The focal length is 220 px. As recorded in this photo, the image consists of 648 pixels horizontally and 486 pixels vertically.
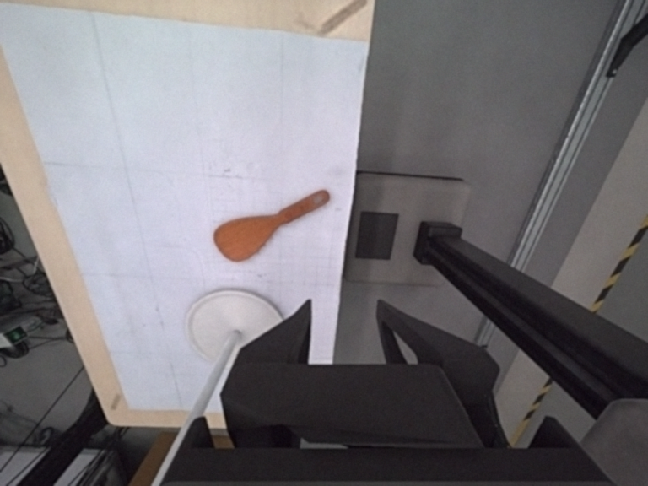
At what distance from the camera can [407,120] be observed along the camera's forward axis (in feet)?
3.031

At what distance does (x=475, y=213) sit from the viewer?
3.537ft

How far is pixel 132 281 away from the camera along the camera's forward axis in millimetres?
432

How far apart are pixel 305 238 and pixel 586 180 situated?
144.1 centimetres

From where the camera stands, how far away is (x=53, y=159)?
13.86 inches

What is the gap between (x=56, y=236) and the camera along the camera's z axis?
41.8 cm

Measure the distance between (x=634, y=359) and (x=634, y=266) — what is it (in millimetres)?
1560

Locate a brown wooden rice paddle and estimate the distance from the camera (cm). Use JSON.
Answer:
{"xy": [243, 230], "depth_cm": 39.3}

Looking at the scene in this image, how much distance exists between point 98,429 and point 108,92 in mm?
1550

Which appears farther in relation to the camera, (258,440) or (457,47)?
(457,47)

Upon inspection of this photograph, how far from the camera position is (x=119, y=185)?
0.368 metres

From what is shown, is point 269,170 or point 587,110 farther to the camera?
point 587,110

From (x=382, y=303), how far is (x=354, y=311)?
1.189m

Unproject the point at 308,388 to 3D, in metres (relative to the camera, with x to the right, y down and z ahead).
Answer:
(-0.005, 0.044, 0.067)

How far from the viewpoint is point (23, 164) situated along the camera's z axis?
0.373 metres

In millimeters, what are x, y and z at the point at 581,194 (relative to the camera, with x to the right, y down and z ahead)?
(1232, -232, 1059)

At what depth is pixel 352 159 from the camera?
36.1 cm

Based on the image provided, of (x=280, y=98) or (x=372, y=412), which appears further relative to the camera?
(x=280, y=98)
